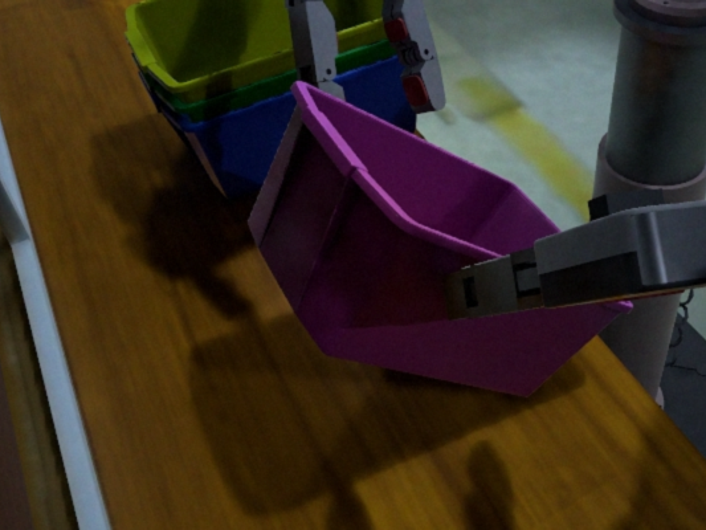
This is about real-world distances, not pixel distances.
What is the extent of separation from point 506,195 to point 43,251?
22.98 inches

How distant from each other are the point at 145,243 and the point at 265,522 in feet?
1.414

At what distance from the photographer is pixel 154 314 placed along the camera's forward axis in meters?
1.007

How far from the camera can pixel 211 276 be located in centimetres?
104.1

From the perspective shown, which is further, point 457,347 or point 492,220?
point 492,220

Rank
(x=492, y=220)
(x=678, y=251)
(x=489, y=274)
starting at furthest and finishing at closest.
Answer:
1. (x=492, y=220)
2. (x=489, y=274)
3. (x=678, y=251)

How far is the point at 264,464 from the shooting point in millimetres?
851

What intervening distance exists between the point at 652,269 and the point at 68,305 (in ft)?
2.581

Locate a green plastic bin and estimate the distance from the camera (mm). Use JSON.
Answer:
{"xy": [266, 88], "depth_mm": 1032}

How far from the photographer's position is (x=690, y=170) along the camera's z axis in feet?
3.749

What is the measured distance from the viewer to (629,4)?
1028mm

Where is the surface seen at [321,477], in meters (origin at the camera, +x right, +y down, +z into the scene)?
(-0.030, 0.204, 0.834)

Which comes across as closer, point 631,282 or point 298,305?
point 631,282

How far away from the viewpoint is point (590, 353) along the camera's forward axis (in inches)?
35.49

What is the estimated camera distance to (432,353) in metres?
0.741

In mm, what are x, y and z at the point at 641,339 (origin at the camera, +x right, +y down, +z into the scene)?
(461, 120, 1371)

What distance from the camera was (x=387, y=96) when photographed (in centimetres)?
112.1

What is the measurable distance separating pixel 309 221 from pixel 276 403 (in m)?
0.267
